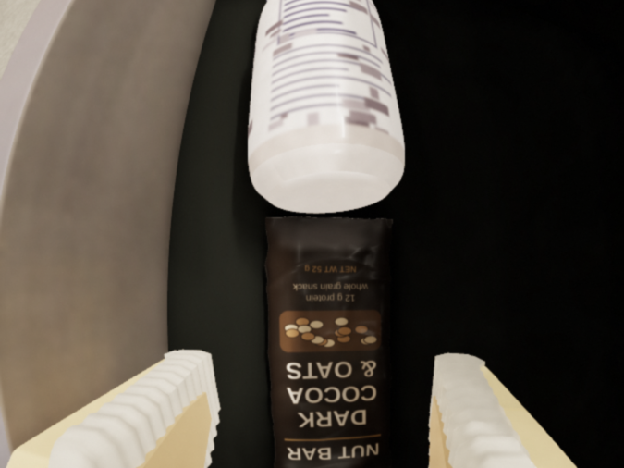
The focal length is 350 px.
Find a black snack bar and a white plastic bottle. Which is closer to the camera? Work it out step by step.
Black snack bar: pixel (338, 398), depth ~ 15.6 cm
White plastic bottle: pixel (307, 74), depth ~ 11.0 cm
Comparison: 11.0 < 15.6
Closer: white plastic bottle
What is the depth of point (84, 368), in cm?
8.4
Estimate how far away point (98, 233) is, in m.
0.095
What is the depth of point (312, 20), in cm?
11.4
